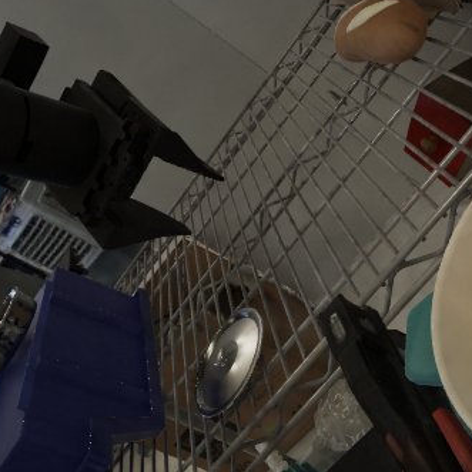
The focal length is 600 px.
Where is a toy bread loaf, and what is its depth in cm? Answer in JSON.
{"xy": [385, 20], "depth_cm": 49.6}
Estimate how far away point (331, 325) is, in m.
0.27
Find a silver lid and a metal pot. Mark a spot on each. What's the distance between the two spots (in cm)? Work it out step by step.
Silver lid: pixel (220, 374), depth ~ 50.7 cm
Metal pot: pixel (7, 338), depth ~ 61.9 cm
Offset across the image ~ 22.4 cm
Depth offset = 61.9 - 50.7 = 11.2 cm
Straight-line distance = sqrt(offset across the image**2 + depth offset**2) = sqrt(22.4**2 + 11.2**2) = 25.0 cm
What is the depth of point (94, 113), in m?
0.41
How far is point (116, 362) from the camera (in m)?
0.62
